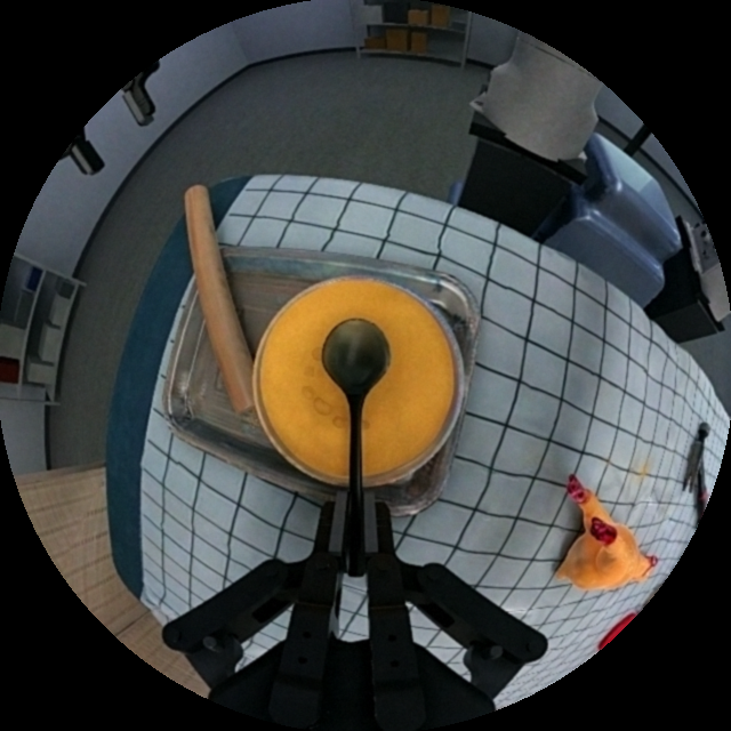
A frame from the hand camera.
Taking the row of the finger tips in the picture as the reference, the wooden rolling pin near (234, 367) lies above it.
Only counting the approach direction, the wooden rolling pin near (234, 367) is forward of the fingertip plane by 0.08 m.
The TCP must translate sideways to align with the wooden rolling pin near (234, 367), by 0.09 m left.
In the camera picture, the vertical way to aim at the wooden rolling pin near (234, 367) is up.
